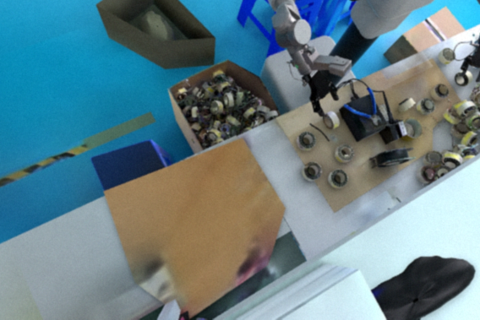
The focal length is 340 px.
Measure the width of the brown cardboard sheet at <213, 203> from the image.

54cm

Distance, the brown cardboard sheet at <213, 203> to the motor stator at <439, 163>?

88cm

